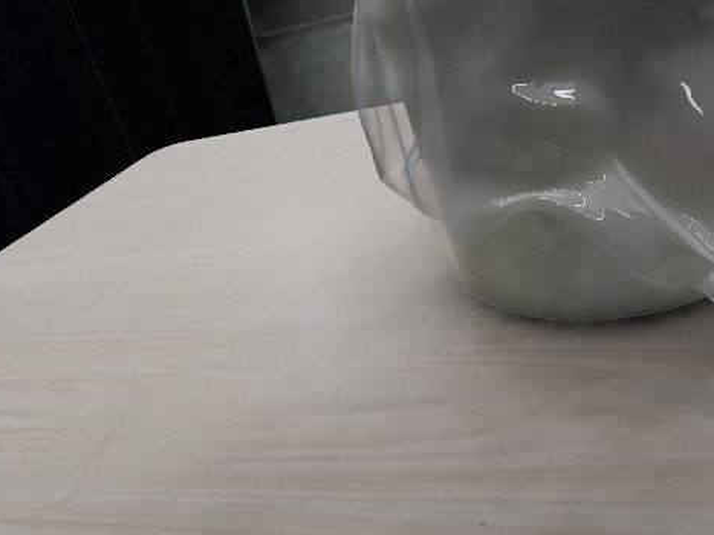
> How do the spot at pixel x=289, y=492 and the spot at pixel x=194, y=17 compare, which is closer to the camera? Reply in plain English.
It's the spot at pixel x=289, y=492.
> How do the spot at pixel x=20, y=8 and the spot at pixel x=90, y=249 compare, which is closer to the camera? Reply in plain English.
It's the spot at pixel x=90, y=249.
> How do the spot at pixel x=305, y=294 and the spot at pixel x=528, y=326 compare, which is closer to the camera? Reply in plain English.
It's the spot at pixel x=528, y=326.
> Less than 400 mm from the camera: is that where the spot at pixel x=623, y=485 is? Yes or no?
Yes
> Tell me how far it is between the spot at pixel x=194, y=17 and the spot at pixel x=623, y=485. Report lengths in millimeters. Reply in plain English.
It comes to 1517 mm.
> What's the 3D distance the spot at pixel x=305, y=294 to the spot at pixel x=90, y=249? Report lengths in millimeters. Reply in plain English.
Straight line: 194 mm.
